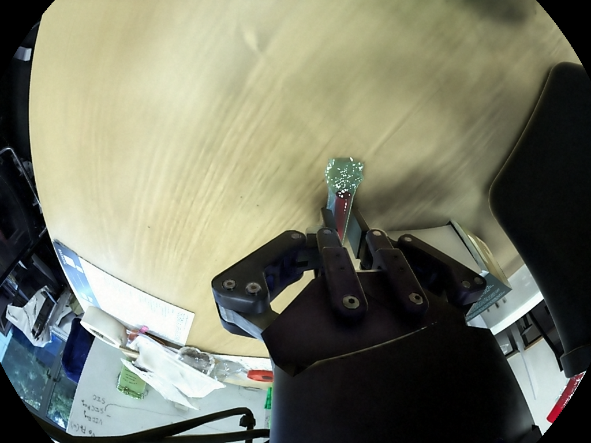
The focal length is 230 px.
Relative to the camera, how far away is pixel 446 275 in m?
0.095

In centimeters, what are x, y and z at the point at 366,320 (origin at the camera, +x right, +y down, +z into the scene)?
(2.5, 3.4, 7.1)

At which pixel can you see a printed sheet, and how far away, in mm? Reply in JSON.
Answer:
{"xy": [166, 319], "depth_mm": 317}

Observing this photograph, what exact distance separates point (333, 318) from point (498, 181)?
0.170 metres

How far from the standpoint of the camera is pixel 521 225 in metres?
0.100

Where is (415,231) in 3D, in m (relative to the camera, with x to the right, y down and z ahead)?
(0.102, 0.008, 0.174)

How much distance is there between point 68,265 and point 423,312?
1.583ft

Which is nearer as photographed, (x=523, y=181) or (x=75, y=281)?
(x=523, y=181)

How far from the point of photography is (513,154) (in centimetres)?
11.2

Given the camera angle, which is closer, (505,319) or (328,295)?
(328,295)

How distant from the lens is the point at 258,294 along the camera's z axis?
0.080 m

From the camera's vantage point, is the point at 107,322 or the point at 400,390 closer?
the point at 400,390

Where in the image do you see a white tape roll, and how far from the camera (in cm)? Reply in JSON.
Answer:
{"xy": [113, 337], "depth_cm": 34.5}

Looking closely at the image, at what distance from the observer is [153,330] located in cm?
36.6

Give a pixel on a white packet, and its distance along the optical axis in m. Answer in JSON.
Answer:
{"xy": [164, 385], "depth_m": 0.372}

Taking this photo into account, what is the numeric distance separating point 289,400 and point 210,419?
61mm

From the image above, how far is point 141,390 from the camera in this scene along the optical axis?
0.445 metres

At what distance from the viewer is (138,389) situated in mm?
434

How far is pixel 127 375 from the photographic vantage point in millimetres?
439
